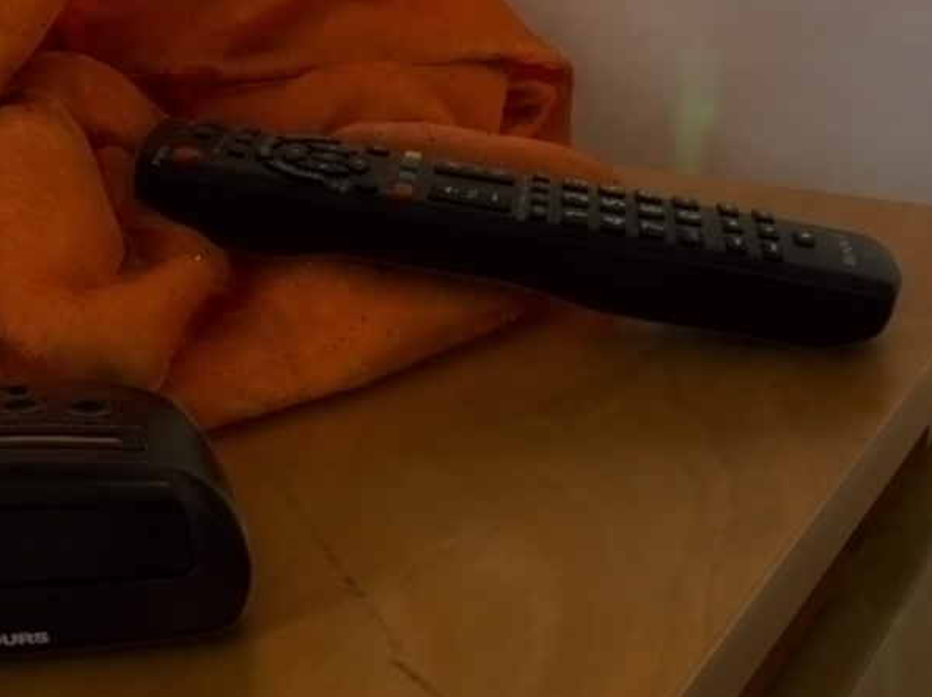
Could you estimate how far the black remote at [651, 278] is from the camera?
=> 47.2 cm.
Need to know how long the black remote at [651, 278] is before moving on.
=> 20.6 cm.
